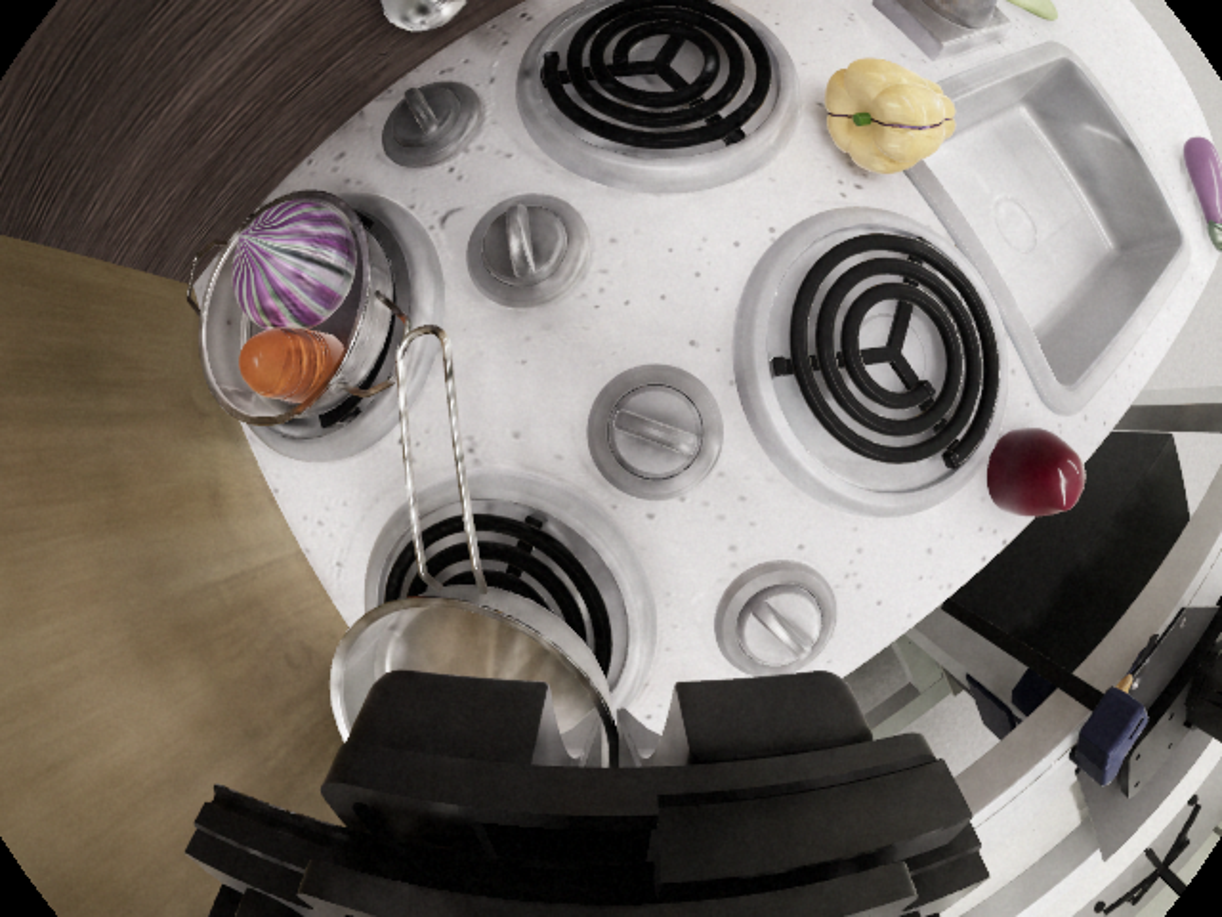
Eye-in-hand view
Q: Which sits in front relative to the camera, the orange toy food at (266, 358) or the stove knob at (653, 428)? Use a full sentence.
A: Between the stove knob at (653, 428) and the orange toy food at (266, 358), the nearer to the camera turns out to be the orange toy food.
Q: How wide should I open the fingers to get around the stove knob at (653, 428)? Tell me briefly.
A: Measured across, the stove knob at (653, 428) comes to 3.4 cm.
